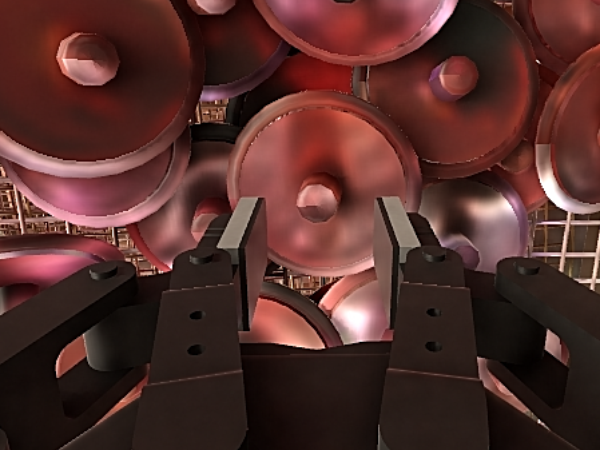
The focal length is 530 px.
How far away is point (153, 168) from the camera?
191mm

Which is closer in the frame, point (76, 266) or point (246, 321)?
point (246, 321)

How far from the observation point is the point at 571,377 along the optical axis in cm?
9.1

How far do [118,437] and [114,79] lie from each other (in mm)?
115

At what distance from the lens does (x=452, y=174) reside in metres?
0.190

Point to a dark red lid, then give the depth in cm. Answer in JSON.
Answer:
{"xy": [78, 99], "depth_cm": 15.4}

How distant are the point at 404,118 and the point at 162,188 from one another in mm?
91

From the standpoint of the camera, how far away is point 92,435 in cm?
7.2

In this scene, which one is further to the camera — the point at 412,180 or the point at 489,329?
the point at 412,180

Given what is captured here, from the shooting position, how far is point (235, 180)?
0.628ft

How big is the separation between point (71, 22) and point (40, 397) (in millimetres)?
103

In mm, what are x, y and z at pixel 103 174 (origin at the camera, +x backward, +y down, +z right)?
(-166, -16, -60)

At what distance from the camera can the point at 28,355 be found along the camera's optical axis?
3.52 inches

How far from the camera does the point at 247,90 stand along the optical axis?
0.184 metres

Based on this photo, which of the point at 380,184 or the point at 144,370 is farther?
the point at 380,184

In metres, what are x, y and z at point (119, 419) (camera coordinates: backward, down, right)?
(-0.075, 0.026, -0.024)

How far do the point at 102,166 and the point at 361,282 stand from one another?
100 millimetres

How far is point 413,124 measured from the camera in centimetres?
18.6
